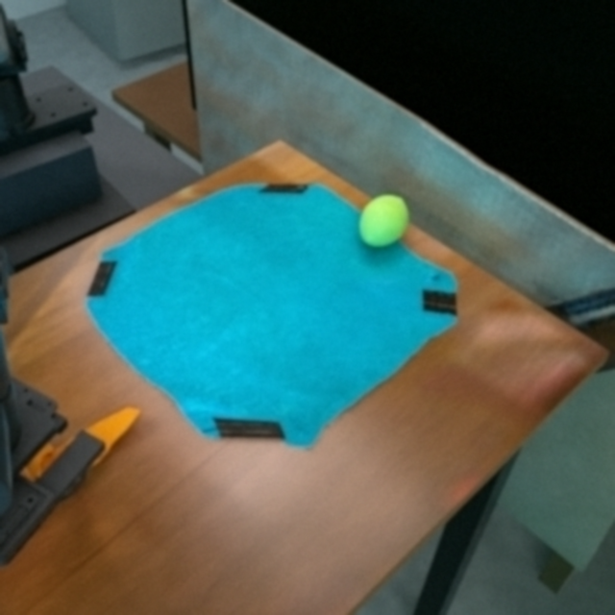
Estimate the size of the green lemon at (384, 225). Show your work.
True span: about 5.2 cm
Edge pixels: (384, 196), (384, 245)
Span in pixels = 245 - 196 = 49 px
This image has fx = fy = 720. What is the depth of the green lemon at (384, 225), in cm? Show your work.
Distance from the camera = focal length * true span / span in pixels = 720 * 5.2 / 49 = 76.4 cm
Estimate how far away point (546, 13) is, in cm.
77.2
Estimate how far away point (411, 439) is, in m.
0.61
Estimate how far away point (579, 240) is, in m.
0.69
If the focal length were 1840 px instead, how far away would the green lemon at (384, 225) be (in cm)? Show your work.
Distance from the camera = focal length * true span / span in pixels = 1840 * 5.2 / 49 = 195.3 cm
